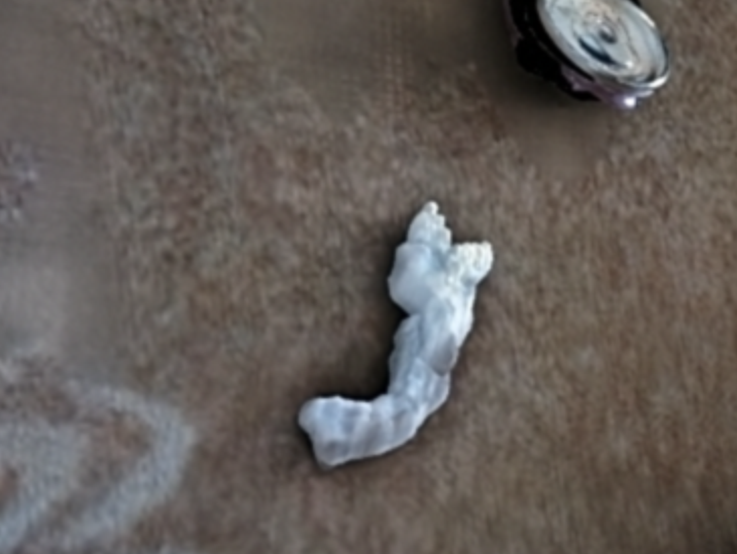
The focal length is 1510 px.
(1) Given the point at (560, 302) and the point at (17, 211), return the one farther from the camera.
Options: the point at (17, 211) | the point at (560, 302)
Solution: the point at (560, 302)
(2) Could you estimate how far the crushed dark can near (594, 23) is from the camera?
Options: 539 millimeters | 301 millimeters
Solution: 539 millimeters
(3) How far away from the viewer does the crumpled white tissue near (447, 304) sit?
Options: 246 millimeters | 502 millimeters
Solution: 502 millimeters
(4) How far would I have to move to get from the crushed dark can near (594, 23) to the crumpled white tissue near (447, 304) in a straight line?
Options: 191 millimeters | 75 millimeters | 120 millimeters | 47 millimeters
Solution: 120 millimeters
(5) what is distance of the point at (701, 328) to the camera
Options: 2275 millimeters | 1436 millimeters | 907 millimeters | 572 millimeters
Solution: 572 millimeters
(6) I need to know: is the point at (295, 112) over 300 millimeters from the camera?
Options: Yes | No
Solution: Yes
